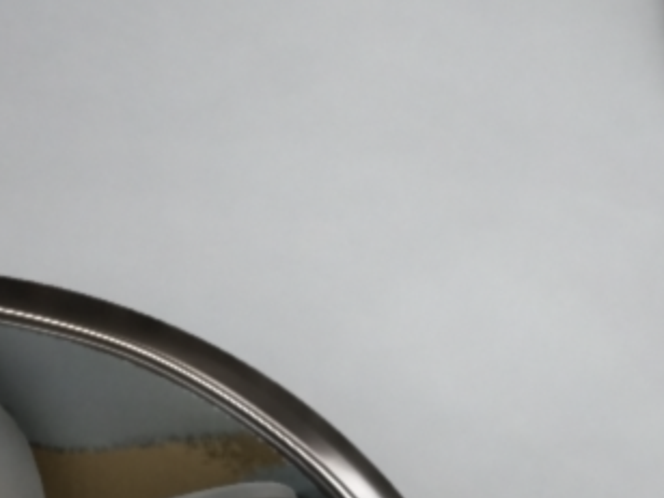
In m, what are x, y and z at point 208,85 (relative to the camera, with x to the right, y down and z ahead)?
(-0.035, -0.046, 0.372)

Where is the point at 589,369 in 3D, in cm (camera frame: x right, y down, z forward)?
(6.5, 3.0, 31.2)

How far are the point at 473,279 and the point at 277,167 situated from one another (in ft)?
0.208

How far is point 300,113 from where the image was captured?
36.8cm

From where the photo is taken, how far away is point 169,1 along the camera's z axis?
0.397 meters

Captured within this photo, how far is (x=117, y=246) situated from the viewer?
1.068ft

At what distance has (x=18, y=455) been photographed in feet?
0.704

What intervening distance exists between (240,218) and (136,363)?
13.0cm

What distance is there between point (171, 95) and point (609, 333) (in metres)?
0.140

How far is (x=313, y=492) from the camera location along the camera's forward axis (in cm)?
19.7

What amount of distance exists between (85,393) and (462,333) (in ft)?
0.411

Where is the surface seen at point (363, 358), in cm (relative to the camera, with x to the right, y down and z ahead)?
(0.8, 2.7, 30.8)

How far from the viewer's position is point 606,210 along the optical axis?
354 mm

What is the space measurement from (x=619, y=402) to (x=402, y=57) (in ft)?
0.449

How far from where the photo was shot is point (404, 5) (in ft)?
1.341

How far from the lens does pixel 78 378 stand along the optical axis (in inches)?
8.47

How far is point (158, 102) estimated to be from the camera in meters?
0.365
